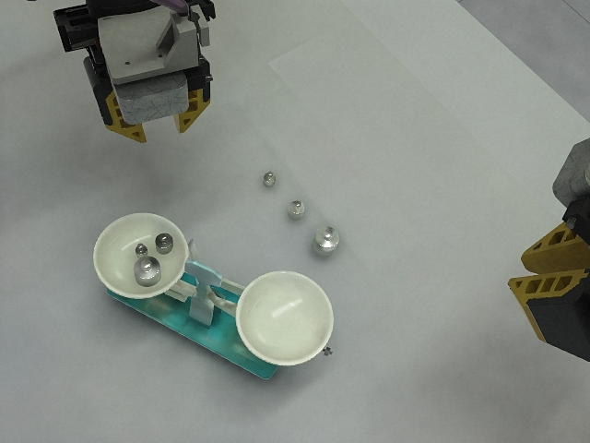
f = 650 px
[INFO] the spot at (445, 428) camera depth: 54.8 centimetres
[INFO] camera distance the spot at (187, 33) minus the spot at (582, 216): 5.0 centimetres
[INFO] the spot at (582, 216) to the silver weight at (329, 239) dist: 29.1 centimetres
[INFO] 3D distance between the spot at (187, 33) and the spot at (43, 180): 29.8 centimetres
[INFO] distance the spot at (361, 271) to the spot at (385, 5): 34.3 centimetres
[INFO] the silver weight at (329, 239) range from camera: 58.6 centimetres
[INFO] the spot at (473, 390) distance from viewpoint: 56.6 centimetres
